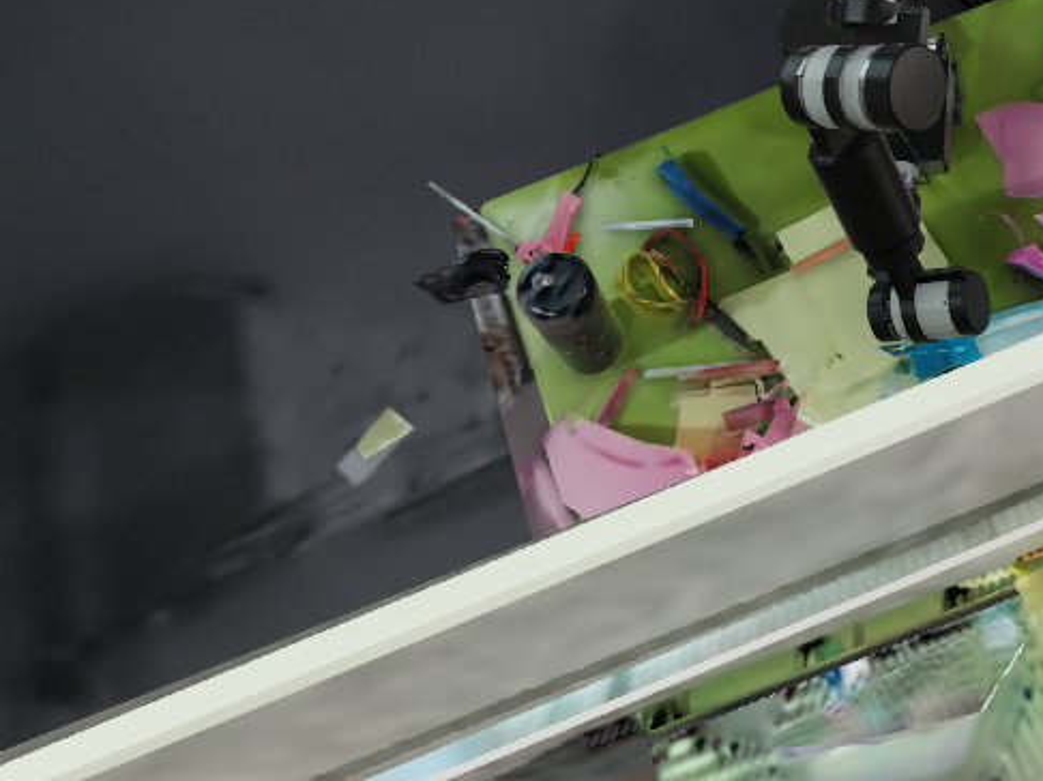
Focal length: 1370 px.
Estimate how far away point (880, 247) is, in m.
1.30
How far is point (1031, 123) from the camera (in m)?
1.59
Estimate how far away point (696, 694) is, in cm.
138.7
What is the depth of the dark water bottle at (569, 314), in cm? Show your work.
True size ≈ 7.8 cm
Edge pixels: (543, 337), (600, 289)
Apparent size = √((600 − 543)² + (337 − 289)²) = 75 px
Distance from the camera = focal length × true size / apparent size = 1370 × 7.8 / 75 = 142.5 cm
